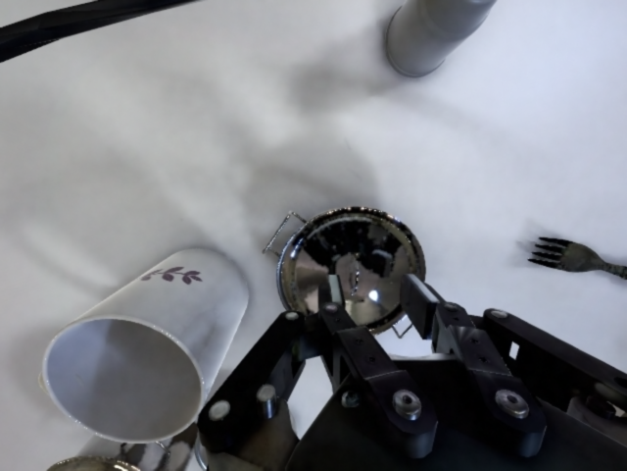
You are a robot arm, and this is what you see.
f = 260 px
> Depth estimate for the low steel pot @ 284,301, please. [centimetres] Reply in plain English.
Maybe 18.4 cm.
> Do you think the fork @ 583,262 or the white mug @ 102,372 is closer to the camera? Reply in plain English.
The white mug is in front.
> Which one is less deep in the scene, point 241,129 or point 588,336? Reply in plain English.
Point 241,129 is the nearer one.
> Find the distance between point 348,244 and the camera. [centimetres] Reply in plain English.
Close to 17.2 cm.
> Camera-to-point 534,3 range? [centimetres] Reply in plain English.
About 17.0 cm from the camera.
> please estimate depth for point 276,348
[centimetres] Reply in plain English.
9.3 cm or so.
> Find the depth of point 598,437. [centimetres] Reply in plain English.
It's about 6.4 cm away.
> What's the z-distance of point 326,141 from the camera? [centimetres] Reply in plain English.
The camera is 19.2 cm from point 326,141.
